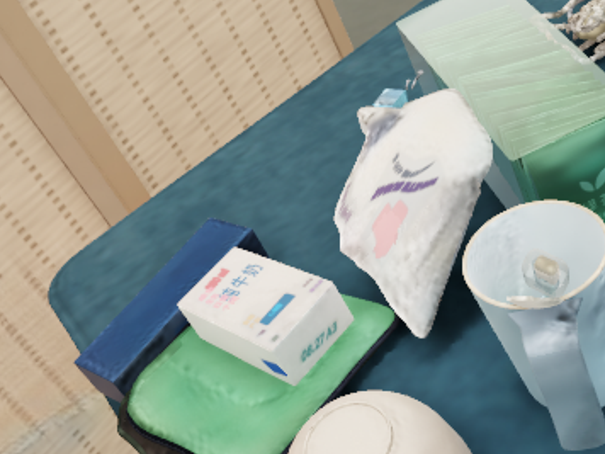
**Estimate the distance from the camera to the light blue cup located at (593, 351).
(A) 18.5 in
(B) 26.8 in**
A

**Next: the spot at pixel (31, 62) or the white bag located at (417, 182), which is closer to the camera?
(A) the spot at pixel (31, 62)
(B) the white bag located at (417, 182)**
B

**Which is the far one, the white milk carton located at (303, 323) or the spot at pixel (96, 306)?
(A) the white milk carton located at (303, 323)
(B) the spot at pixel (96, 306)**
B

**What's the distance from my viewpoint to the green rectangular pouch located at (228, 437)?
(A) 49.4 in
(B) 23.2 in**
B

**What's the distance to the spot at pixel (92, 249) from the camera position?
(A) 33.8 in
(B) 61.3 in
(C) 110.9 in
(D) 18.7 in**
A

**For this image, determine the depth of the spot at pixel (379, 199).
(A) 34.7 in
(B) 51.6 in
(C) 76.8 in
(D) 23.3 in**
D

**In this image, which is closer: the spot at pixel (288, 230) or the spot at pixel (400, 415)?
(A) the spot at pixel (400, 415)
(B) the spot at pixel (288, 230)**
A

